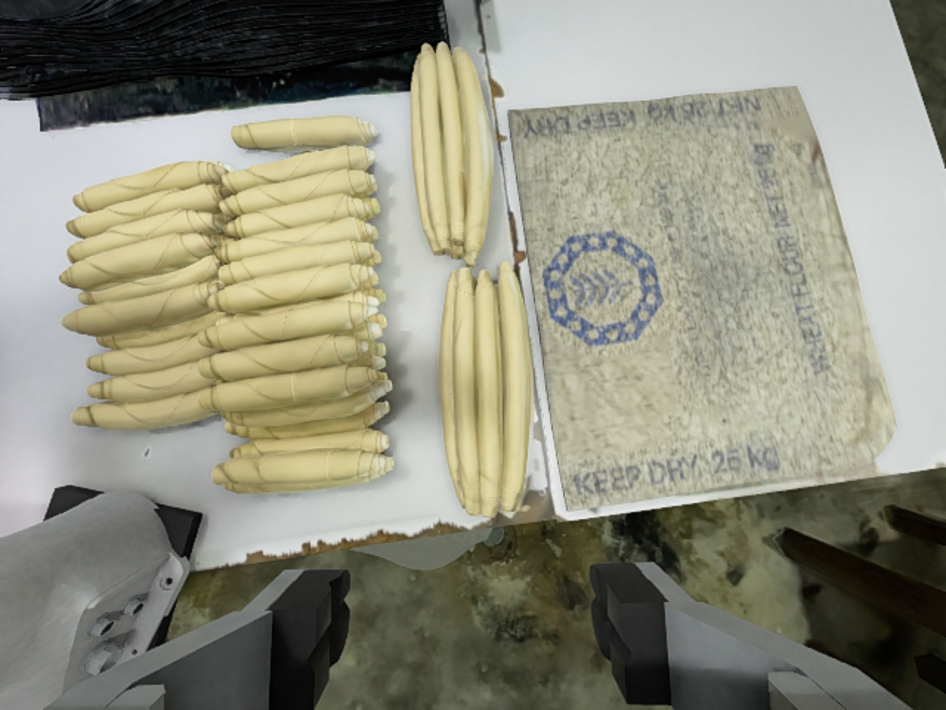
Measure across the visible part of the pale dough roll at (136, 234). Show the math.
Real size ≈ 18.5 cm
Edges: (68, 248), (221, 217)
Size in pixels = √((221 − 68)² + (248 − 217)²) = 156 px
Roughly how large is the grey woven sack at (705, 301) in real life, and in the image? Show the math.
Real size ≈ 55.3 cm
Edges: (676, 96), (732, 484)
Size in pixels = √((732 − 676)² + (484 − 96)²) = 392 px
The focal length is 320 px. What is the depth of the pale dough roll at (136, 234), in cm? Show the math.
Distance from the camera = focal length × real size ÷ size in pixels = 320 × 18.5 ÷ 156 = 37.9 cm
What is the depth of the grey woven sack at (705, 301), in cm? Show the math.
Distance from the camera = focal length × real size ÷ size in pixels = 320 × 55.3 ÷ 392 = 45.1 cm
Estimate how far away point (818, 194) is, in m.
0.464
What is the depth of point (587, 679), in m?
1.173
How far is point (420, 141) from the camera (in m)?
0.446
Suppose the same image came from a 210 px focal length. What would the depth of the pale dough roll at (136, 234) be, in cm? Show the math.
Distance from the camera = focal length × real size ÷ size in pixels = 210 × 18.5 ÷ 156 = 24.9 cm
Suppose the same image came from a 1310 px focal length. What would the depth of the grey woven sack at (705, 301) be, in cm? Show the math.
Distance from the camera = focal length × real size ÷ size in pixels = 1310 × 55.3 ÷ 392 = 184.8 cm
